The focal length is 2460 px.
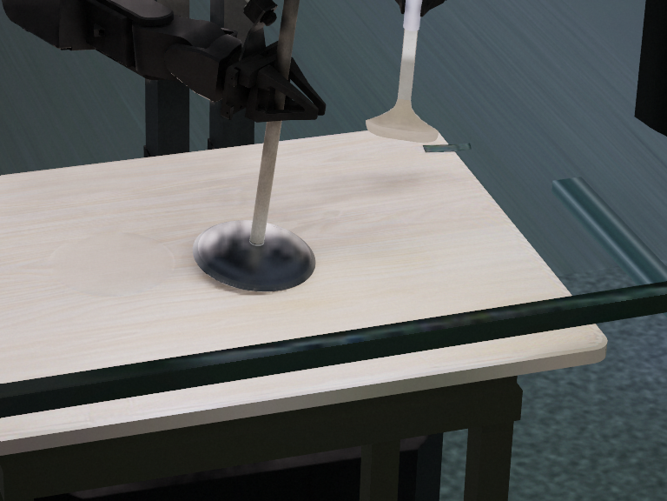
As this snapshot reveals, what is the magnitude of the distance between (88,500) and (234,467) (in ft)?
0.702

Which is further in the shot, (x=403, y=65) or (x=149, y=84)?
(x=149, y=84)

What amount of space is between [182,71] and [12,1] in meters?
0.340

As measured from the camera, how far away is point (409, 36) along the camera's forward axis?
9.631ft

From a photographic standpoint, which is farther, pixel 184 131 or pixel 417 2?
pixel 184 131

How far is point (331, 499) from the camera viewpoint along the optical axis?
348.5cm

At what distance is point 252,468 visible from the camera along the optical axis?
343.3 cm

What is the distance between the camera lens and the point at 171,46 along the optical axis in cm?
284.0

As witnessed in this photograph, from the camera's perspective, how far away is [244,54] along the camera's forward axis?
9.194 feet

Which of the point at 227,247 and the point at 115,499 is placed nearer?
the point at 227,247

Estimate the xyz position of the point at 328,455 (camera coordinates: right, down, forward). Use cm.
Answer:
(-0.7, 28.8, 346.7)

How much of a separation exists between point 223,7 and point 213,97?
22.09 inches

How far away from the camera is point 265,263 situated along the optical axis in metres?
2.900

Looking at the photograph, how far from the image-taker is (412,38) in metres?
2.938

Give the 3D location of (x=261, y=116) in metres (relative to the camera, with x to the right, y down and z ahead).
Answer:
(-0.082, -0.152, 2.812)

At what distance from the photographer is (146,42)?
9.421ft

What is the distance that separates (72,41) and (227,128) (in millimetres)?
501
